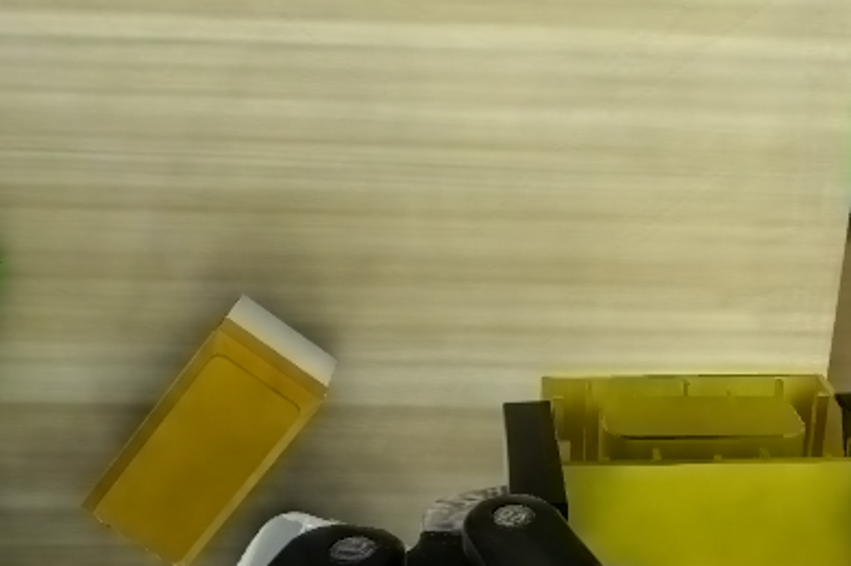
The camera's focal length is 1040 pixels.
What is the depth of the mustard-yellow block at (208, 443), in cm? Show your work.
True size ≈ 6.9 cm
Opposite edges: (133, 541), (295, 331)
Size in pixels = √((295 − 133)² + (541 − 331)²) = 265 px
Distance from the camera = focal length × true size ÷ size in pixels = 1040 × 6.9 ÷ 265 = 27.1 cm
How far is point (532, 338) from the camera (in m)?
0.29
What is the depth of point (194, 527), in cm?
27.1
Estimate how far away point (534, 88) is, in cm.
26.9
